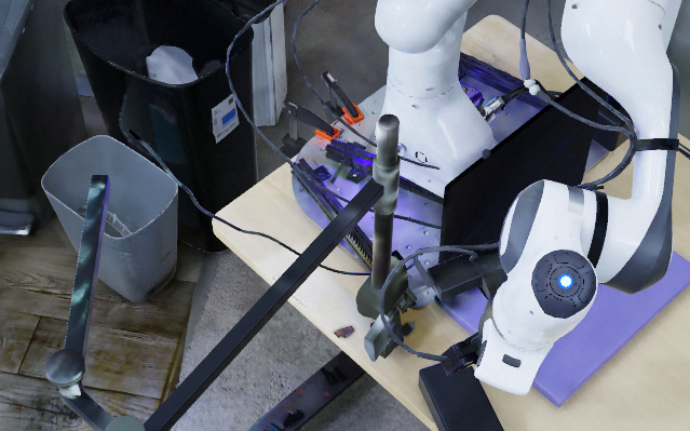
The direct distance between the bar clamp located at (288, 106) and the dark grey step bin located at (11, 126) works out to 0.7 m.
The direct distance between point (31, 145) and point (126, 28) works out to 0.3 m.
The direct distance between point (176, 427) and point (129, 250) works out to 0.4 m.
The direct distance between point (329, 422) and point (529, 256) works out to 1.3 m.
